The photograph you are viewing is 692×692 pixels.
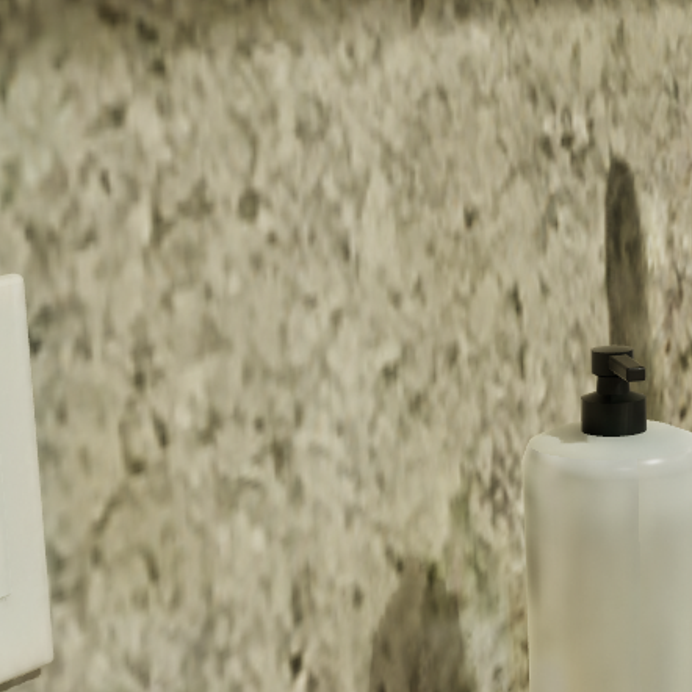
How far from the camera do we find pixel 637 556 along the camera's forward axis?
80.5 centimetres

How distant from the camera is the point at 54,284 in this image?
714 millimetres

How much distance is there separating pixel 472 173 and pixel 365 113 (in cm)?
7.6

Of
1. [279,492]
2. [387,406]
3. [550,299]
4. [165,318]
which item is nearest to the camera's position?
[165,318]

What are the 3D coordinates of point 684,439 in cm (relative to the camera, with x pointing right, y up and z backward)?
(11.5, -3.2, -81.9)

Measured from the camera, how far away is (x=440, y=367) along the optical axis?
0.90 metres

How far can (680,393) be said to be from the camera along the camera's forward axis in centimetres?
106.3

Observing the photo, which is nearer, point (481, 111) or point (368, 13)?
point (368, 13)

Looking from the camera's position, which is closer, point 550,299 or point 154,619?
point 154,619

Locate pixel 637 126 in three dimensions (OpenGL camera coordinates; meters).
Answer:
(0.124, 0.093, -1.019)

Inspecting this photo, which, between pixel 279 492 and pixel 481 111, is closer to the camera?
pixel 279 492

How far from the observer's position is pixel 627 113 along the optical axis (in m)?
1.01

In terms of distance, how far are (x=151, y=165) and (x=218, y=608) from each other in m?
0.15

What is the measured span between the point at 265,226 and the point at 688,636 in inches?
7.90

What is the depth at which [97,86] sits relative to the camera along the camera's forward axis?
726mm

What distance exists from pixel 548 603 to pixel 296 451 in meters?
0.10

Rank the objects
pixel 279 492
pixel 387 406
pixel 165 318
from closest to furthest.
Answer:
pixel 165 318 < pixel 279 492 < pixel 387 406

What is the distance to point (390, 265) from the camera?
0.86 metres

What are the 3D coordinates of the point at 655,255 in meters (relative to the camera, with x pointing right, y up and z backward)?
(0.134, 0.039, -1.037)

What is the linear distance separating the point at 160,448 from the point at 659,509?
0.17 metres

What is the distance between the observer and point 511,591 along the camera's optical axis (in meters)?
0.95

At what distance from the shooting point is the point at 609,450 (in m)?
0.81
